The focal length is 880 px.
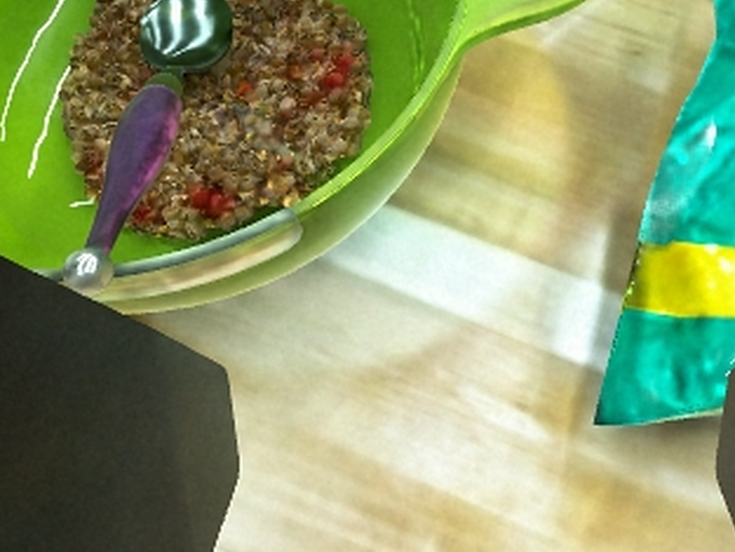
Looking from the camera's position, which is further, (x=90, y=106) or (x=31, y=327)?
(x=90, y=106)

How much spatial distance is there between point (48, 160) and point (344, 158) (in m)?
0.099

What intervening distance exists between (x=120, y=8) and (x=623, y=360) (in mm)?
214

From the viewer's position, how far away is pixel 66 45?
1.050 ft

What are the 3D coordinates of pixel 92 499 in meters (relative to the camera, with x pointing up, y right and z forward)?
(-0.013, -0.015, 0.053)

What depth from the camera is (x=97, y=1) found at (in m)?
0.318

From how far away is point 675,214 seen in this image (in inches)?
10.00

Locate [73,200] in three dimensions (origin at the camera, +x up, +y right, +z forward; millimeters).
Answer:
(26, -95, 300)

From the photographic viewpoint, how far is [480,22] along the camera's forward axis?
218 mm

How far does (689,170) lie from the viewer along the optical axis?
0.839 feet

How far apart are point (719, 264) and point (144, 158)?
0.526 feet

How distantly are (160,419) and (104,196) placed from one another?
0.165 meters

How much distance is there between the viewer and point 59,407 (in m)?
0.049

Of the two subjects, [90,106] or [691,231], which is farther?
[90,106]

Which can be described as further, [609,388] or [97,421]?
[609,388]

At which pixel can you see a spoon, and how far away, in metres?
(142, 153), 0.230 metres

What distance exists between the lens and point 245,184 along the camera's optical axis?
28.9 cm

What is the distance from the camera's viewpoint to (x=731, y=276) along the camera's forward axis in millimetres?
238
